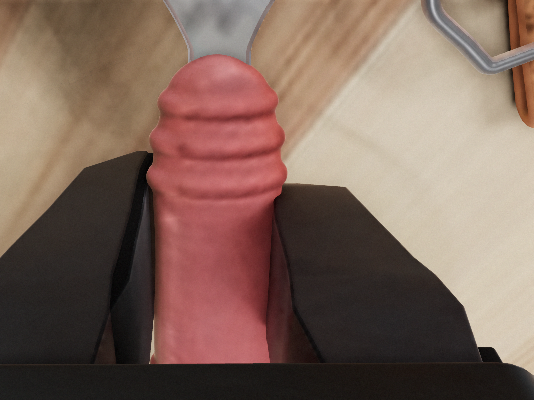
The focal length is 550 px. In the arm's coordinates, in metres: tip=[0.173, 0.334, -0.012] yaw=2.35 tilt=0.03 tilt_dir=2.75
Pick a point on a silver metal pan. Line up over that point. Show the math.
Silver metal pan: pixel (477, 56)
Where the gripper would land: (213, 154)
Error right in the picture ≈ 0.046 m
Error up in the picture ≈ 0.026 m
Picture right, in the arm's axes = (cos(yaw), sin(yaw)) = (cos(2.35), sin(2.35)) = (-0.703, 0.711)
Picture up, in the arm's axes = (-sin(yaw), cos(yaw)) = (-0.711, -0.703)
Move = error right × picture right + error up × picture up = 0.046 × (-0.703, 0.711) + 0.026 × (-0.711, -0.703) = (-0.051, 0.014) m
Goal = tip + move = (0.173, 0.334) + (-0.051, 0.014) = (0.122, 0.348) m
Length of the move = √((-0.051)² + 0.014²) = 0.053 m
Already lined up (within 0.02 m)? 0.053 ≥ 0.02, so no
